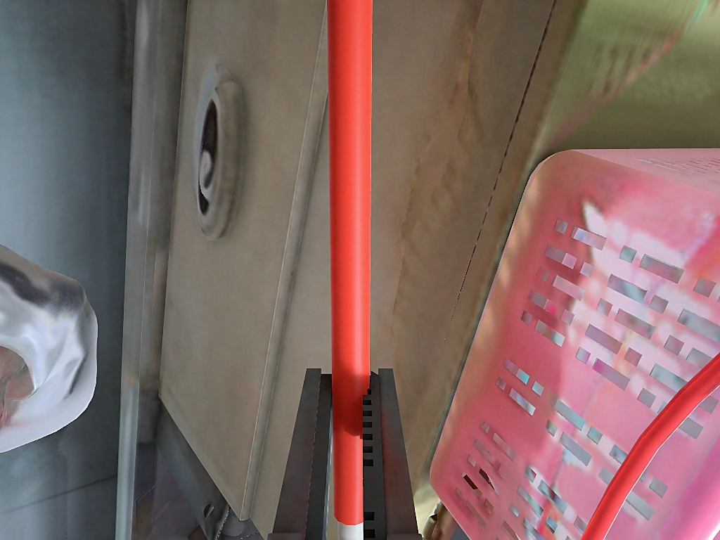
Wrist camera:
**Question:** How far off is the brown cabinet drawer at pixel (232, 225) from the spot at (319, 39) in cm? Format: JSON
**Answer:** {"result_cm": 16.4}

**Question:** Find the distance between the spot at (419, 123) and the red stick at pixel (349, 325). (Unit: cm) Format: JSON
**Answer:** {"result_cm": 20.3}

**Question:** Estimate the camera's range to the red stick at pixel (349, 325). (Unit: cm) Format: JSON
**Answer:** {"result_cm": 14.5}

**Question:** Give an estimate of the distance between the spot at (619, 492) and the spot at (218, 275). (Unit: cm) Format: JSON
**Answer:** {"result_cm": 37.7}

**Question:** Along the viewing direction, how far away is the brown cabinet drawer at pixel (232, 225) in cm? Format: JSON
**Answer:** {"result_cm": 47.8}

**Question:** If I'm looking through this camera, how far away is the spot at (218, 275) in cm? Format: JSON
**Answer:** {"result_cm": 50.8}

